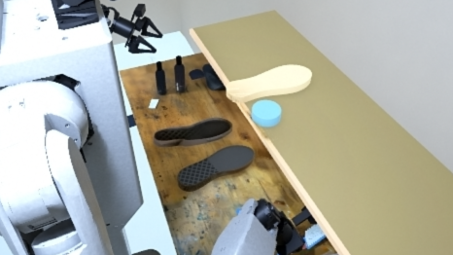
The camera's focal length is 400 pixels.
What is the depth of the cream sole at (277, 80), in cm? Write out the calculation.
Actual span: about 25.9 cm
Opposite edges: (226, 91), (311, 74)
Span in the image = sqrt((311 - 226)^2 + (91 - 74)^2) = 87 px
Depth = focal length * actual span / span in the image = 400 * 25.9 / 87 = 119.1 cm
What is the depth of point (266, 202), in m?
0.912
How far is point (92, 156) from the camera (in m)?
0.710
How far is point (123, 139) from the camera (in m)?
0.705
